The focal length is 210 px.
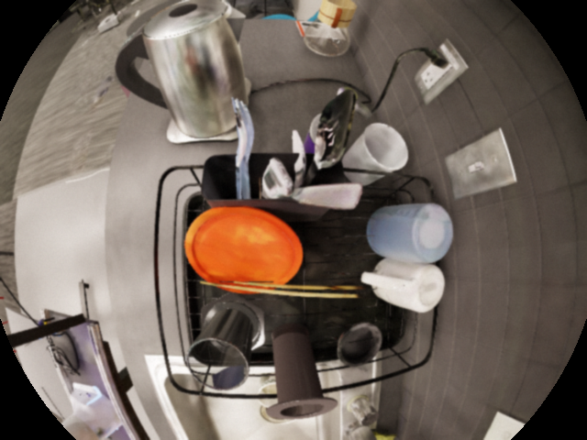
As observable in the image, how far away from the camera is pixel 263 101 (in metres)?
0.402

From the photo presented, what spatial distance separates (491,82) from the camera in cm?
14.1

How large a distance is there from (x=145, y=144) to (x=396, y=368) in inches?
28.85

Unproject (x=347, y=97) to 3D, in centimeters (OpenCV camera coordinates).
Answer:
(4.8, -10.9, 16.4)

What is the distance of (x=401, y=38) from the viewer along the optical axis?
0.885ft

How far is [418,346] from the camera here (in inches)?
12.80

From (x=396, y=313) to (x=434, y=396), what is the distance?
0.205 meters

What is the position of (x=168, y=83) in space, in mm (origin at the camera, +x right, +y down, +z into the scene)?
(-170, -185, 213)

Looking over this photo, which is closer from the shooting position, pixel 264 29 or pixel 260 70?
pixel 260 70

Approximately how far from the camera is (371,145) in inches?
14.88

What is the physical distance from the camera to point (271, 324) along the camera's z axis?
0.326m

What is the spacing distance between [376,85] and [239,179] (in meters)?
0.401

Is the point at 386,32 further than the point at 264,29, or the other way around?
the point at 264,29

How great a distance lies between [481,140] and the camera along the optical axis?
18.6 centimetres

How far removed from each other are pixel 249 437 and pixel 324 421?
0.233 metres

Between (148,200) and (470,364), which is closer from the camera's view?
(470,364)

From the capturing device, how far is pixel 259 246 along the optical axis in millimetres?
262

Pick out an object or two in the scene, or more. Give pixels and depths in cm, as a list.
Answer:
- white peeler [272,178]: 20.3 cm
- black ladle [335,111]: 19.0 cm
- dark cup [288,351]: 23.5 cm
- black dish rack [225,396]: 20.1 cm
- orange plate [249,257]: 27.3 cm
- silver kettle [186,53]: 17.2 cm
